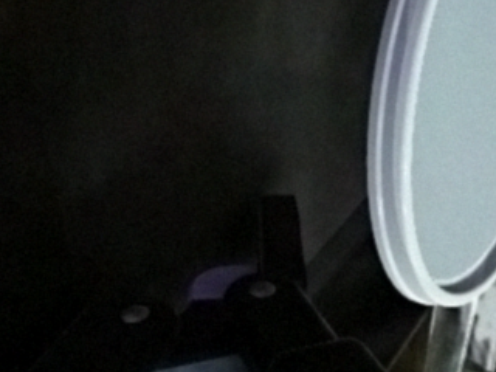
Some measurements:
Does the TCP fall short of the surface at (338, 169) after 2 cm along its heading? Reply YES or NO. YES
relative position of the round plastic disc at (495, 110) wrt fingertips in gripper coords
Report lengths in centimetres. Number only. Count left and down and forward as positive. [-3.4, -0.9, +5.7]
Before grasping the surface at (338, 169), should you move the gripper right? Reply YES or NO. NO
